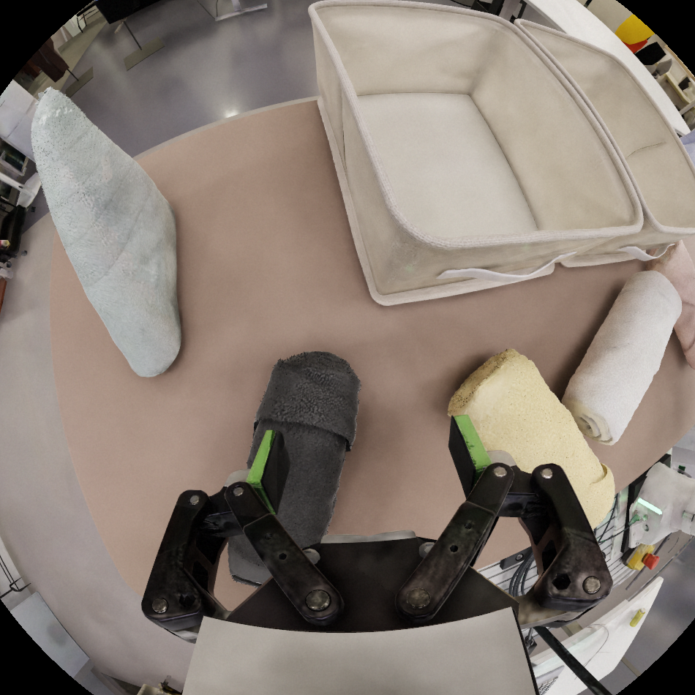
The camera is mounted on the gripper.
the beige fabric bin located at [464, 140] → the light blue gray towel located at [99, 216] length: 37.1 cm.
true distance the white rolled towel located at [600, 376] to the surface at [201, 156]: 48.9 cm.
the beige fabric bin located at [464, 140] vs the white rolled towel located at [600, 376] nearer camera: The white rolled towel.
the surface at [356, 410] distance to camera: 21.6 cm.
